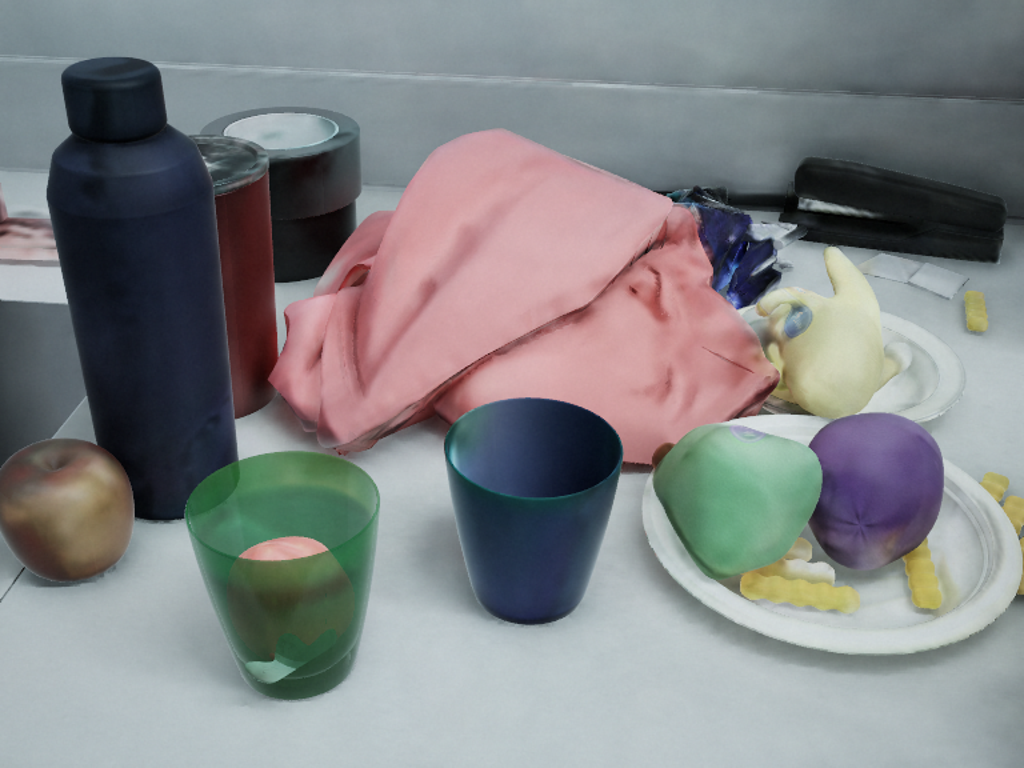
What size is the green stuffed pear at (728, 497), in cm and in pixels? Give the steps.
True size ≈ 7.1 cm
Edges: (672, 526), (815, 454)
Apparent size = √((815 - 672)² + (526 - 454)²) = 160 px
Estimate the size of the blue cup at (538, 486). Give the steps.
True size ≈ 10.2 cm
Edges: (526, 397), (557, 619)
Apparent size = √((557 - 526)² + (619 - 397)²) = 224 px
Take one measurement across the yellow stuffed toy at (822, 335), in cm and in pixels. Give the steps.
True size ≈ 7.7 cm
Edges: (785, 288), (871, 398)
Apparent size = √((871 - 785)² + (398 - 288)²) = 140 px
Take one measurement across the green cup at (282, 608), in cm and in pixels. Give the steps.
True size ≈ 10.3 cm
Edges: (282, 452), (282, 700)
Apparent size = 700 - 452 = 248 px
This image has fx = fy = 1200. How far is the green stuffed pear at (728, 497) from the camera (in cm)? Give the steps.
Distance = focal length · true size / apparent size = 1200 · 7.1 / 160 = 53.2 cm
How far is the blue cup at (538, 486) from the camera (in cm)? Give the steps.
Distance = focal length · true size / apparent size = 1200 · 10.2 / 224 = 54.6 cm
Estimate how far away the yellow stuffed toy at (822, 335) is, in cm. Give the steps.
Distance = focal length · true size / apparent size = 1200 · 7.7 / 140 = 66.0 cm
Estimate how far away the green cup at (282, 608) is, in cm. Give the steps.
Distance = focal length · true size / apparent size = 1200 · 10.3 / 248 = 49.8 cm
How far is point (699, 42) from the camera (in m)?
0.929
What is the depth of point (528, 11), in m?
0.932
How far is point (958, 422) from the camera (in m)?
0.698
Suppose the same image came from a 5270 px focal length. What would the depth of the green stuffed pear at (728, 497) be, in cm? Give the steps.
Distance = focal length · true size / apparent size = 5270 · 7.1 / 160 = 233.9 cm
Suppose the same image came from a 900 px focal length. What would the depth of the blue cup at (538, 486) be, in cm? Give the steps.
Distance = focal length · true size / apparent size = 900 · 10.2 / 224 = 41.0 cm
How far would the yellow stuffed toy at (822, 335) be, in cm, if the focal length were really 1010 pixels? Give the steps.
Distance = focal length · true size / apparent size = 1010 · 7.7 / 140 = 55.5 cm
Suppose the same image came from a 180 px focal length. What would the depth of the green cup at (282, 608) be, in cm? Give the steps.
Distance = focal length · true size / apparent size = 180 · 10.3 / 248 = 7.5 cm
